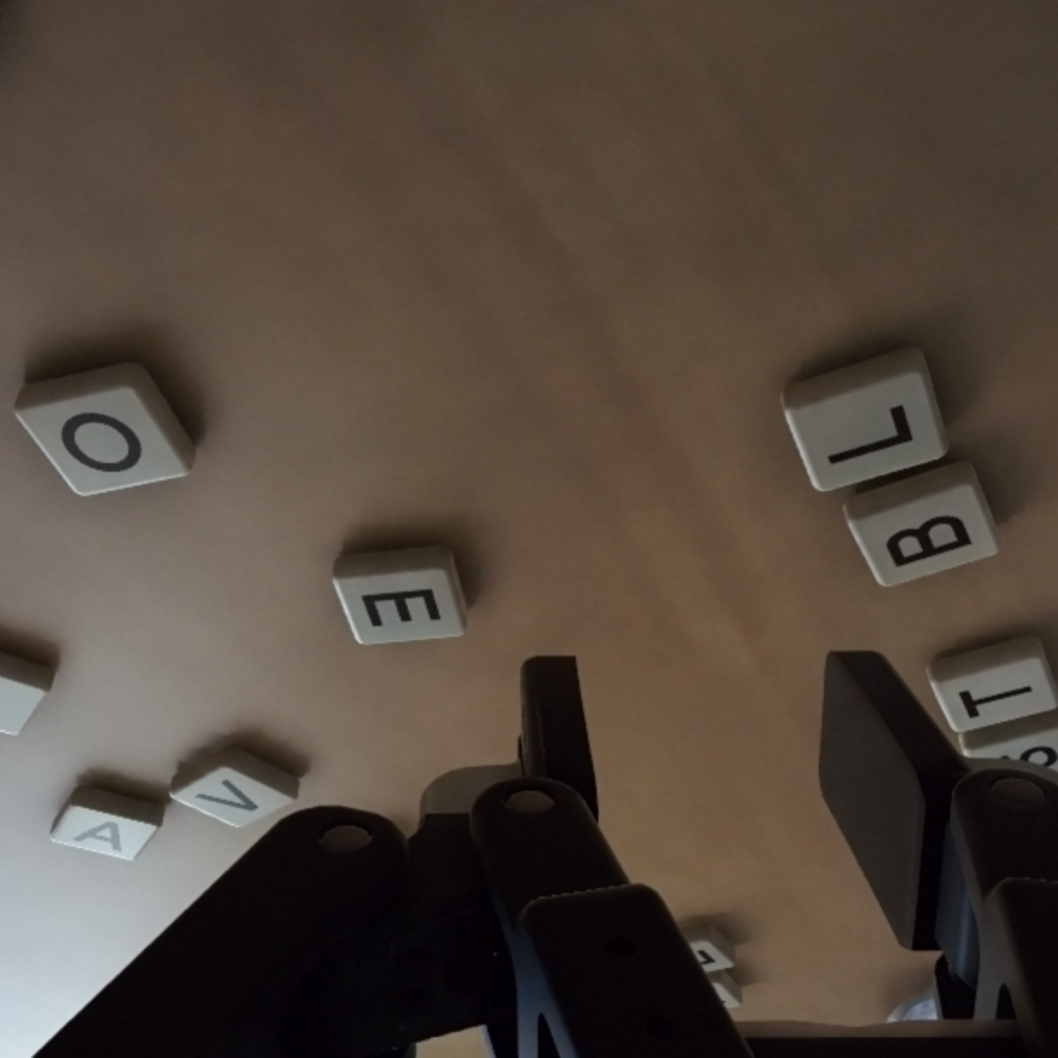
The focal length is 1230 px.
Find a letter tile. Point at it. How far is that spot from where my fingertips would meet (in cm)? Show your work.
Where the fingertips would meet: at (696, 714), depth ≈ 17.1 cm
Letter tile: at (129, 819), depth ≈ 24.7 cm
Forward = object depth − fingertip depth = 24.7 − 17.1 = 7.6 cm
Right of the fingertips ≈ -10.0 cm
Down from the fingertips ≈ 3.4 cm
Distance = √(forward² + right² + down²) = √(7.6² + (-10.0)² + 3.4²) = 13.0 cm
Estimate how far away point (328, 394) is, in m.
0.17
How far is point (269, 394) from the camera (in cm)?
16.9
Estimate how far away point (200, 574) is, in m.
0.20
